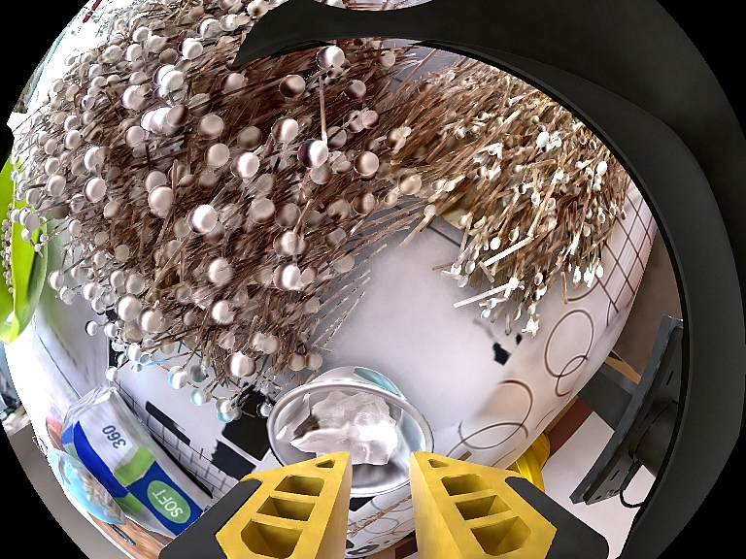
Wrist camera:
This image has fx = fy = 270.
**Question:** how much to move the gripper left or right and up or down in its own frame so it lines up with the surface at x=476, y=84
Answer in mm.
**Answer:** Move the gripper 51 mm to the right and 155 mm up.

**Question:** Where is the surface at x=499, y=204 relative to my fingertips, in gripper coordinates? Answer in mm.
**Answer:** The hand-frame displacement from the fingertips to the surface at x=499, y=204 is 60 mm to the right, 91 mm up and 58 mm forward.

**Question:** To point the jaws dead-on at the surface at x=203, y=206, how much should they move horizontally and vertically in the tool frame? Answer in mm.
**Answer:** To center the surface at x=203, y=206 on the tool axis, the gripper moves 58 mm to the left and 87 mm up.

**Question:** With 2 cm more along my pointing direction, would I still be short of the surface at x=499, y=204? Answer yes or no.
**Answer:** yes

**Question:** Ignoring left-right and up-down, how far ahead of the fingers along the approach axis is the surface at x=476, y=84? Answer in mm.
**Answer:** Roughly 57 mm.

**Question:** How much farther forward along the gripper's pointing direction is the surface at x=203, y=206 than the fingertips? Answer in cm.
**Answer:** The surface at x=203, y=206 is 1.2 cm ahead.

